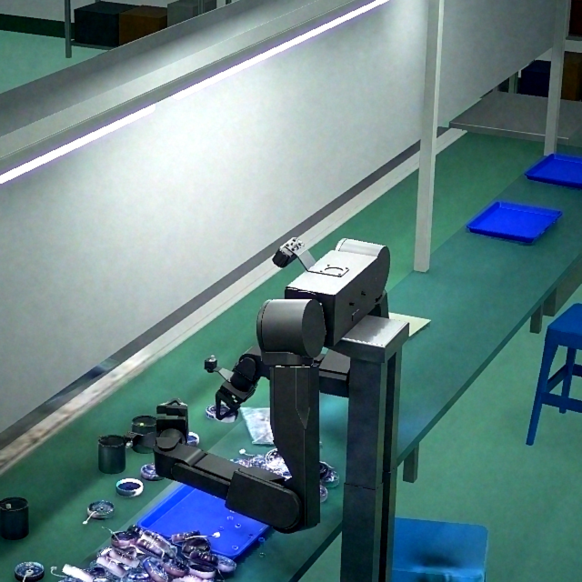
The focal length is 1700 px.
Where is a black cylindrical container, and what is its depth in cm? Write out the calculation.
Location: (109, 456)
Endpoints: (111, 434), (112, 473)
Span in pixels = √((112 - 111)² + (473 - 434)²) = 39 px
Actual span ≈ 9.8 cm
Distance = focal length · actual span / span in pixels = 1700 · 9.8 / 39 = 427.2 cm
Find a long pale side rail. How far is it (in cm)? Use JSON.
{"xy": [250, 279], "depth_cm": 538.7}
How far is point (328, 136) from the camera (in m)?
4.621
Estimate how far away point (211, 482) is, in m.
3.524
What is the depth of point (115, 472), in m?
4.121
